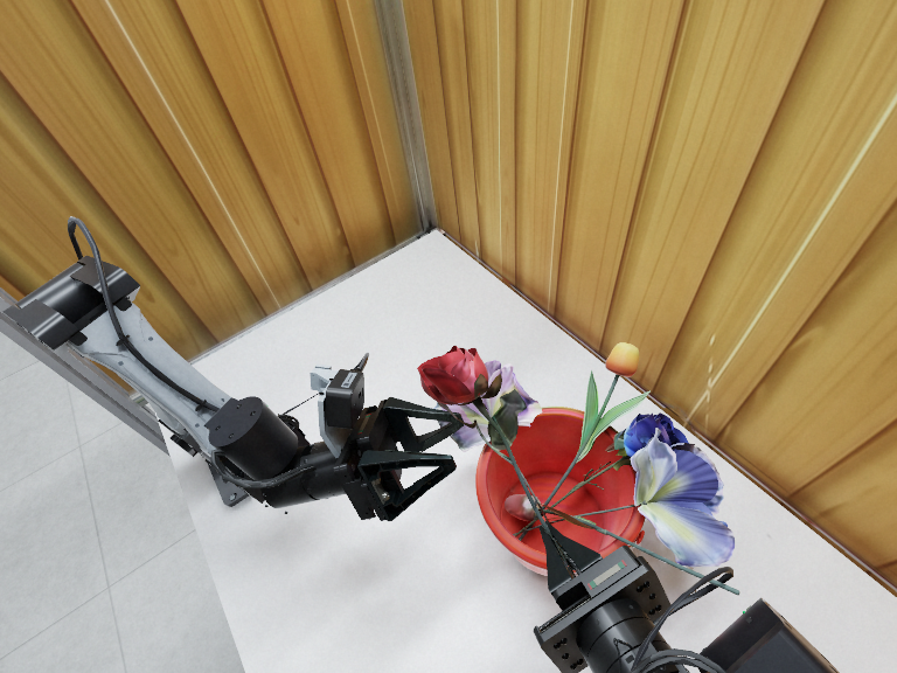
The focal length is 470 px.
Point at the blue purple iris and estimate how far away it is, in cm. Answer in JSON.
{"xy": [670, 474], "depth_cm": 45.7}
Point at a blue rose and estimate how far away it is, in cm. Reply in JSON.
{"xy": [624, 442], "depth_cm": 53.1}
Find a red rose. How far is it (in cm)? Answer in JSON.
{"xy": [449, 370], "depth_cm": 37.7}
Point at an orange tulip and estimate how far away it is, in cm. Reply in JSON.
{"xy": [626, 359], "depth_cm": 55.0}
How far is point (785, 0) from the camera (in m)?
0.372
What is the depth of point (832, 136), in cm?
39.4
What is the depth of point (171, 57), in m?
0.681
